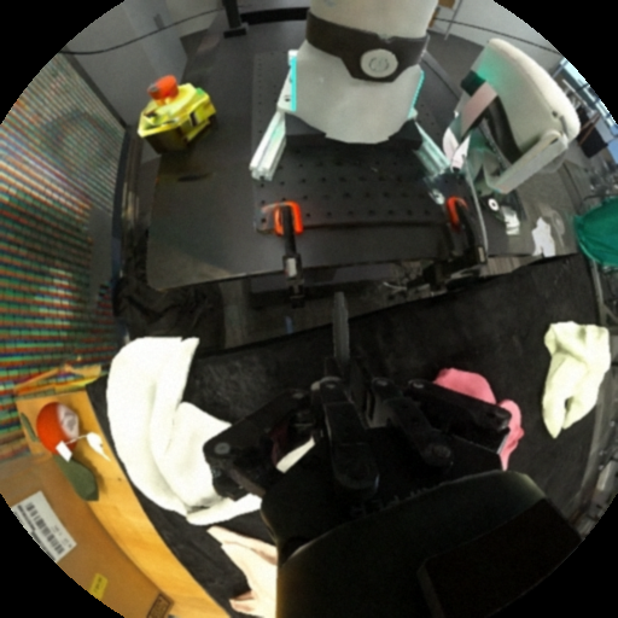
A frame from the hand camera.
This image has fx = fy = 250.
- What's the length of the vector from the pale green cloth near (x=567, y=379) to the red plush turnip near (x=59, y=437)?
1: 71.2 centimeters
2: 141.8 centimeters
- 1
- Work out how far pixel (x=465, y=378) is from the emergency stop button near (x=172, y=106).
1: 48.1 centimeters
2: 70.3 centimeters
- 1
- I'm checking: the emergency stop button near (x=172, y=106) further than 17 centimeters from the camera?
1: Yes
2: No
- 1
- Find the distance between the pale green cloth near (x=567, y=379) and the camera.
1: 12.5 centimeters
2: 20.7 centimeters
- 2
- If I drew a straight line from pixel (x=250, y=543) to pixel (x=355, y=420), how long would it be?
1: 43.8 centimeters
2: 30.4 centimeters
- 2
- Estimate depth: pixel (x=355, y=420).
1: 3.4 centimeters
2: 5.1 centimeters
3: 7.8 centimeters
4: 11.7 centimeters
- 3
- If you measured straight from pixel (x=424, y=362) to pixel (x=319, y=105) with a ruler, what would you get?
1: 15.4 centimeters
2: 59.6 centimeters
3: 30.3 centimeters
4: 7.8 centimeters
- 3
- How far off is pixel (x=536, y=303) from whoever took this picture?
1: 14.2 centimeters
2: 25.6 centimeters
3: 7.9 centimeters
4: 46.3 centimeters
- 2
